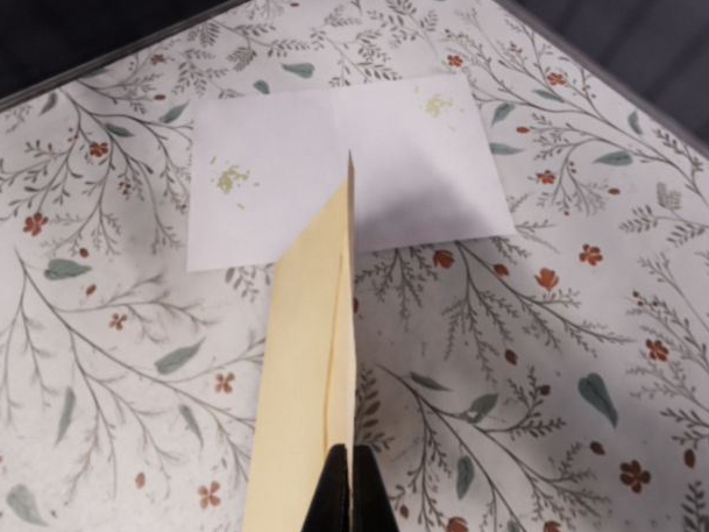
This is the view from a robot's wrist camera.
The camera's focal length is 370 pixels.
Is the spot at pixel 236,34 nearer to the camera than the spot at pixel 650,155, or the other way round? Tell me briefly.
The spot at pixel 650,155.

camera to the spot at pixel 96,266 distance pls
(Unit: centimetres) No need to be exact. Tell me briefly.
27 centimeters from the camera.

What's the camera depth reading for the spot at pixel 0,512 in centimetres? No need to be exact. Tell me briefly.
I'd estimate 21 centimeters.

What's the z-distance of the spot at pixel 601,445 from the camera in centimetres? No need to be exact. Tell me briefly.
Somewhere near 22 centimeters.

